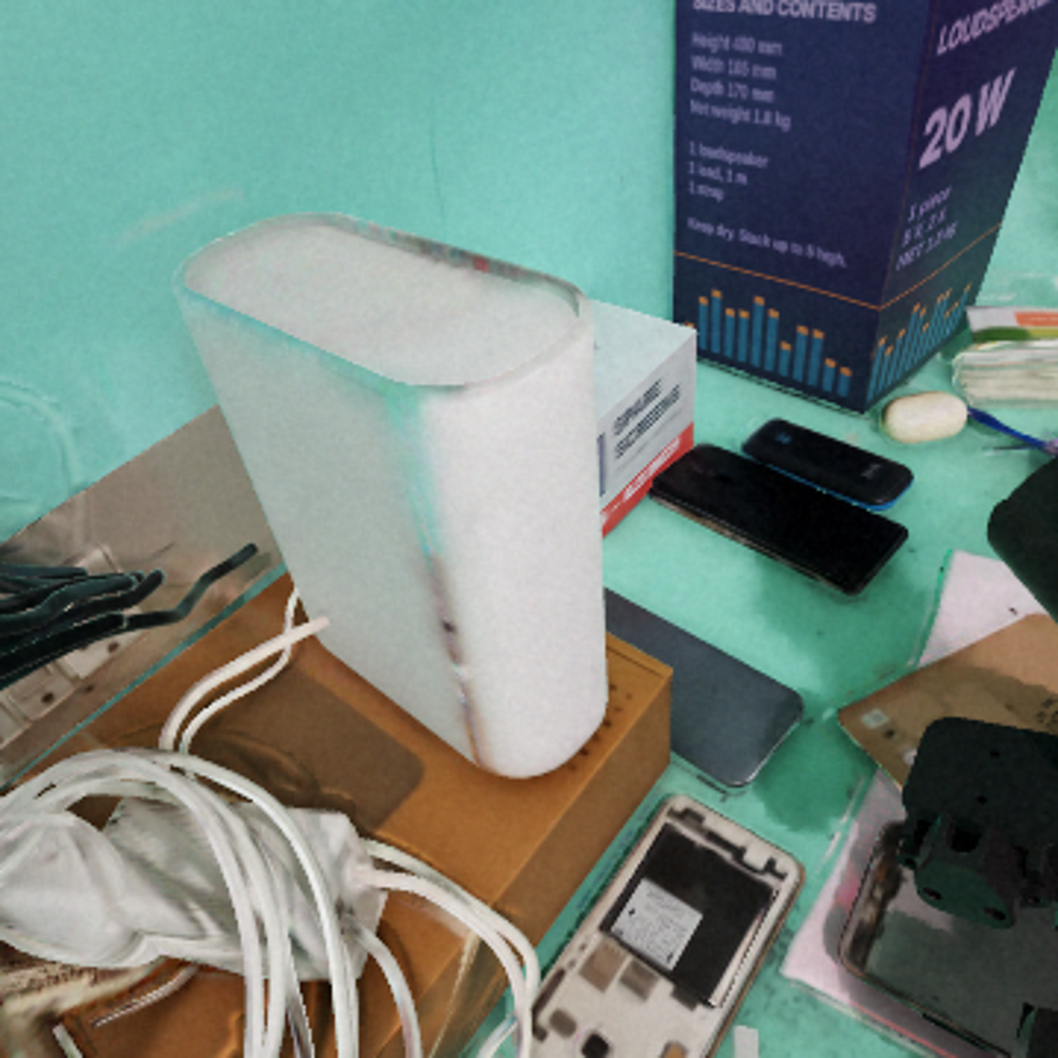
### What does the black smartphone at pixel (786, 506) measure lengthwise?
In real life, the black smartphone at pixel (786, 506) is about 164 mm long.

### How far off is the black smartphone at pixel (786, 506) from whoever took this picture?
The black smartphone at pixel (786, 506) appears at a camera distance of 576 mm.

